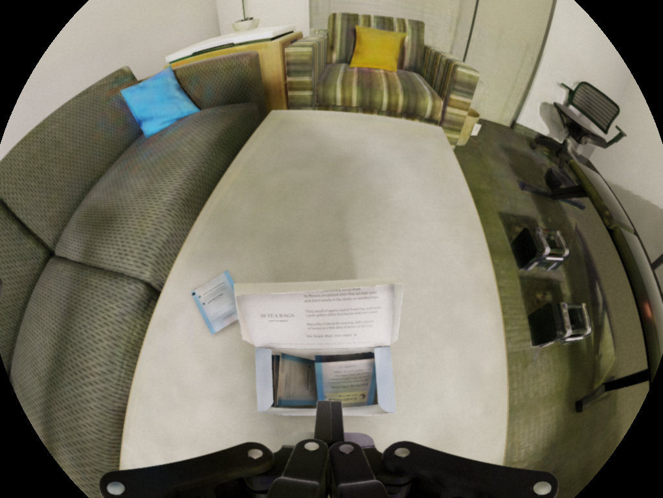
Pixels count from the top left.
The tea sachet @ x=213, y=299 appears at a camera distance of 12.4 in.
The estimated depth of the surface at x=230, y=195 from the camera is 17.4 in.
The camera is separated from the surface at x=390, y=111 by 37.9 in.
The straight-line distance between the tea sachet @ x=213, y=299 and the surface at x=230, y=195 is 8.8 in.
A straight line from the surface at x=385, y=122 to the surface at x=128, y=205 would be 29.1 in long.
